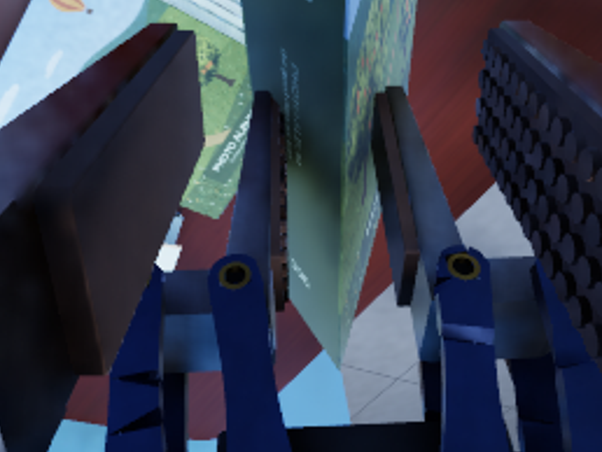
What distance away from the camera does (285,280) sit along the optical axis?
0.133m

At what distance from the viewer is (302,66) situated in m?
0.132

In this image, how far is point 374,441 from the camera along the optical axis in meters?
0.100

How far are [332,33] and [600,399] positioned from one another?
3.03 inches

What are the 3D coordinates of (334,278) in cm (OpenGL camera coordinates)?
(0.9, -1.3, -17.0)

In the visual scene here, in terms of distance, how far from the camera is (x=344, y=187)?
13.9cm

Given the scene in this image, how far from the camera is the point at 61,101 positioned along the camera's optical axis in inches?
2.50

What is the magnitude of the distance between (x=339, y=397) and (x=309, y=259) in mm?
847

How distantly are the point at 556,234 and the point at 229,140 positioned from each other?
36.8 cm

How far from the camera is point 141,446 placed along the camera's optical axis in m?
0.096

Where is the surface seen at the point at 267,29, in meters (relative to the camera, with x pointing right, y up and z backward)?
(-0.008, 0.048, -0.140)

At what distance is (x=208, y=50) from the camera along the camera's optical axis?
37.6cm

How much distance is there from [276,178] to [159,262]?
1.116ft

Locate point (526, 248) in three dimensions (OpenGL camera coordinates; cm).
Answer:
(66.6, -5.1, -181.0)

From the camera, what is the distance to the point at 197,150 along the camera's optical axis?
0.318ft

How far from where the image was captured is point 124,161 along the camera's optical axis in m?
0.062
